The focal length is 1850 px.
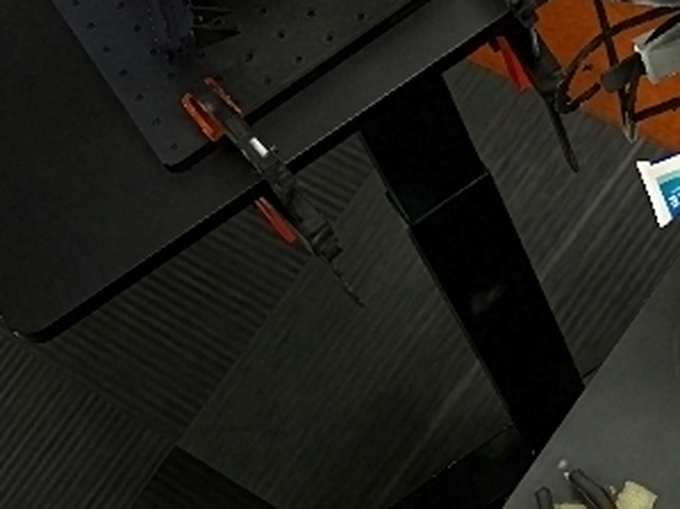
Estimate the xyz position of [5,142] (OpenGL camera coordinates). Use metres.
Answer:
(-0.233, 0.078, -1.298)

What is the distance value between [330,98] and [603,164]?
103.7cm

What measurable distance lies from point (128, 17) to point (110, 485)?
3.385 ft

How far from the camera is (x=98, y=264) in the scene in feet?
4.035

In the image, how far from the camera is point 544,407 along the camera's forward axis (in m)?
1.893

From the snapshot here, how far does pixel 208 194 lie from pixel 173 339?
3.527 ft

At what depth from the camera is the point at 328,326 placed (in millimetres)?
2232

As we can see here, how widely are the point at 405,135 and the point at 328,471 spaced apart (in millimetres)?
814

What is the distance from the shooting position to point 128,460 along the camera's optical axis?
2230mm

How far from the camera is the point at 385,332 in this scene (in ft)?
7.233

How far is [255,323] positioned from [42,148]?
996mm

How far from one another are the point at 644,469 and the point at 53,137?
46.6 centimetres

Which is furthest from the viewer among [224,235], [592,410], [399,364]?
[224,235]

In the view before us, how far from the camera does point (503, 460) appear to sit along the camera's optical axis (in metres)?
1.998

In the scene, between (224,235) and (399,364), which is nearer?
(399,364)

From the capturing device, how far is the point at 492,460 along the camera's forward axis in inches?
78.83

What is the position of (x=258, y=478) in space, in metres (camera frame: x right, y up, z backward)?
(-0.096, -0.263, -2.167)

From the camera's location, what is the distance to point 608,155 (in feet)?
7.297

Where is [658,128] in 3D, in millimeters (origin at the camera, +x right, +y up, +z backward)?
(383, 152, -2221)

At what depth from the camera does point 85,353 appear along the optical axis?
231.8 cm

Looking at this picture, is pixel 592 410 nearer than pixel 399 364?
Yes

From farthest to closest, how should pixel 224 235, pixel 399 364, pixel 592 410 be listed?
pixel 224 235, pixel 399 364, pixel 592 410
